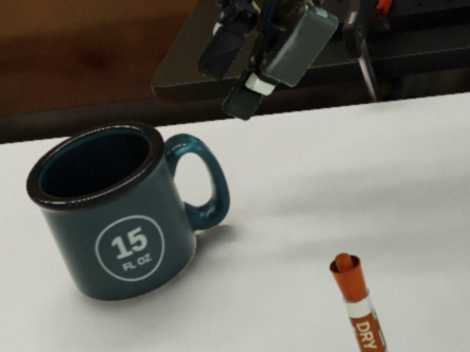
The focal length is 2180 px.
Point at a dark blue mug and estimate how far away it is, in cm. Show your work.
Pixel: (129, 253)
Opposite edges: (55, 243), (217, 159)
Apparent span = sqrt((217 - 55)^2 + (243 - 159)^2) = 182 px
True span: about 13.0 cm
Depth = focal length * true span / apparent span = 2180 * 13.0 / 182 = 155.7 cm
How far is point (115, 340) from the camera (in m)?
1.52
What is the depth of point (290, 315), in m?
1.48
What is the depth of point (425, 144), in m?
1.61
